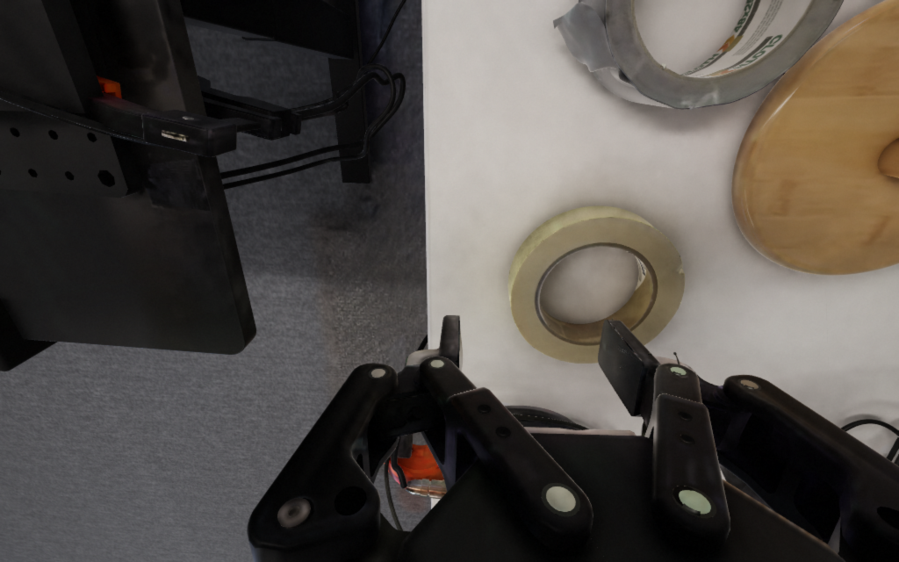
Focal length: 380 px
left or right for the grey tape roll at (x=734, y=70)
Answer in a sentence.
Relative to the gripper, the grey tape roll at (x=734, y=70) is on the right.

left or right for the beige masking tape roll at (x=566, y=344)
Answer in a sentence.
Relative to the gripper, the beige masking tape roll at (x=566, y=344) is on the right.

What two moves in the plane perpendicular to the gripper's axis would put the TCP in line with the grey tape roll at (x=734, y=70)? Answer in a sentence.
The alignment correction needed for the grey tape roll at (x=734, y=70) in the gripper's own frame is 10 centimeters right and 11 centimeters up.

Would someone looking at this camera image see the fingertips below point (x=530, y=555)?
No.

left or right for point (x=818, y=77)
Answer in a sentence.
Relative to the gripper, point (x=818, y=77) is on the right.

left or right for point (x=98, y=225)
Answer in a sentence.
Relative to the gripper, point (x=98, y=225) is on the left.

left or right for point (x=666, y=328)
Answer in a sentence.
Relative to the gripper, point (x=666, y=328) is on the right.

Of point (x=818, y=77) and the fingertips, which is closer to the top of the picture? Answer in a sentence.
Point (x=818, y=77) is nearer the top of the picture than the fingertips.

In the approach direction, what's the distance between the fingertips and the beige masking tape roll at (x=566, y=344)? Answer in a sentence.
The beige masking tape roll at (x=566, y=344) lies ahead of the gripper tips, along the gripper axis, by 10 centimeters.

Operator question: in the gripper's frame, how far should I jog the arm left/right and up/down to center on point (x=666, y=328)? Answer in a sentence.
The in-plane displacement from the gripper axis to point (x=666, y=328) amounts to 13 centimeters right and 6 centimeters down.

